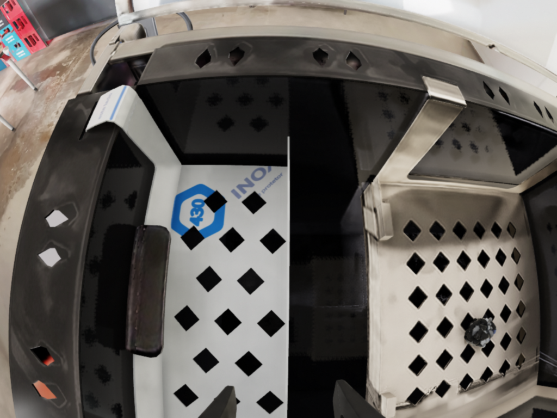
distance from camera to the white perforated metal panel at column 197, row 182 (inches)? Answer: Close to 7.8 in.
distance from camera to the large perforated metal tray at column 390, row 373 (inches)? Answer: Close to 6.8 in.
distance from camera to the spot at column 345, row 184 (inches)? Answer: Close to 9.7 in.
distance from camera to the spot at column 360, row 189 (inches)? Answer: Close to 10.1 in.
